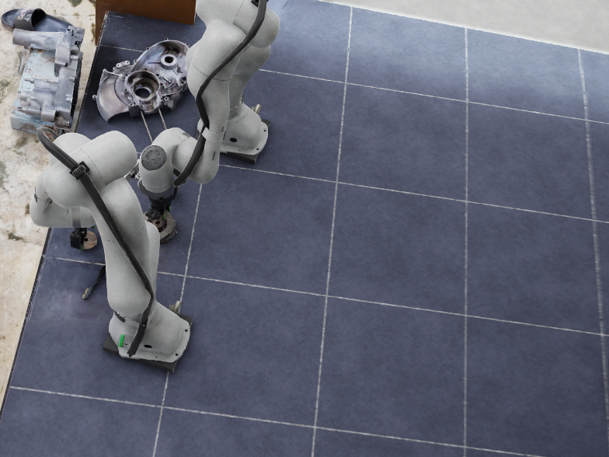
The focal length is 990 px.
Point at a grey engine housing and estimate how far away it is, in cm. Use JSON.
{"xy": [159, 75], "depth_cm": 322.7}
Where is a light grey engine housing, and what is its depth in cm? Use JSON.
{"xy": [53, 95], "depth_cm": 317.9}
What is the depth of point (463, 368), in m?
2.866
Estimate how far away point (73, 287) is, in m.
2.838
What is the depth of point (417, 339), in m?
2.896
